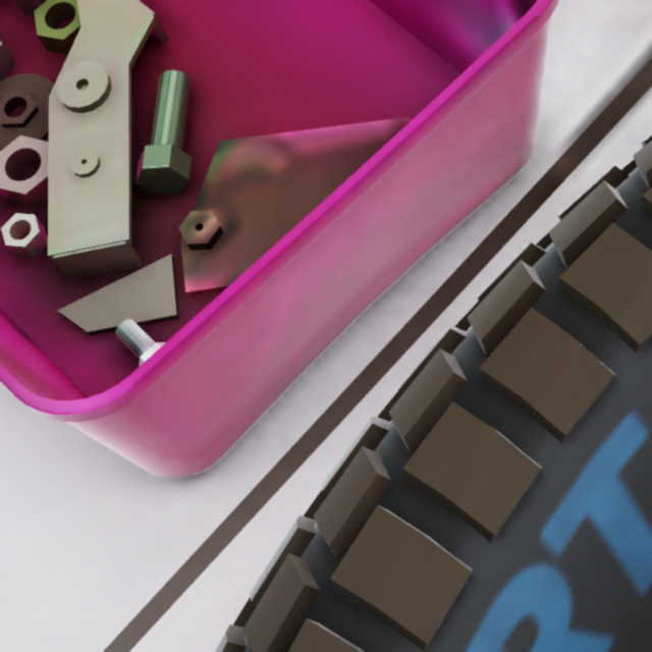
What's the distance from my viewpoint to the plate located at (119,305)?
=> 47.4 cm
Straight-line distance, the bolt located at (168,155) to the plate located at (119,305)?
=> 3.7 cm
Tell me the depth offset from the spot at (518,599) to the nut located at (37,237).
=> 25.0 cm
Depth of the bolt located at (168,155) from the viewer?
=> 47.8 cm
What's the camera's distance to the spot at (182,245)?
=> 47.7 cm
Pick the nearer of the spot at (343,560) and the spot at (193,434).
=> the spot at (343,560)
distance from camera to the spot at (178,204)?
=> 48.5 cm
